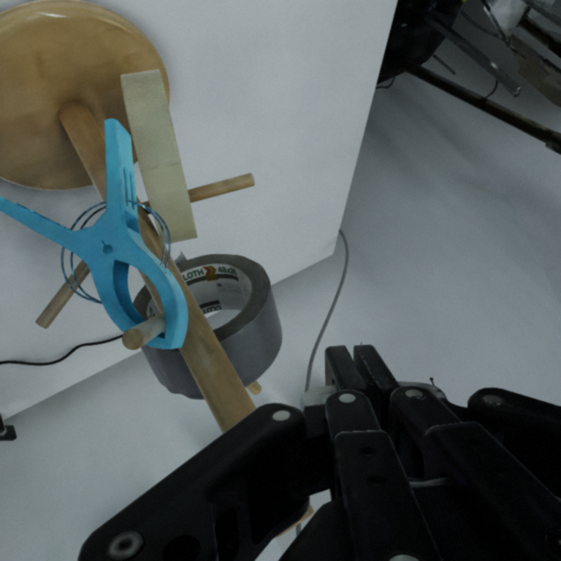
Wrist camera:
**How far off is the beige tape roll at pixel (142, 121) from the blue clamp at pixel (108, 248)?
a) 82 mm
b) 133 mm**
a

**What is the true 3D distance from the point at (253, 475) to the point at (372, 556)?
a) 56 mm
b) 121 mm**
a

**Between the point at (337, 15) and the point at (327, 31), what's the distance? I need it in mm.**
16 mm

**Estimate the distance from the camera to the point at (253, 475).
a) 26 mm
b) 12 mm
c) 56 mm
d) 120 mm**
d

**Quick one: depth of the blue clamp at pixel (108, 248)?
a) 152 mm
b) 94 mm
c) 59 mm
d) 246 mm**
d

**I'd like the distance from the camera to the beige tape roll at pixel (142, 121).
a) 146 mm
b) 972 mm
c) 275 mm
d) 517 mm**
c

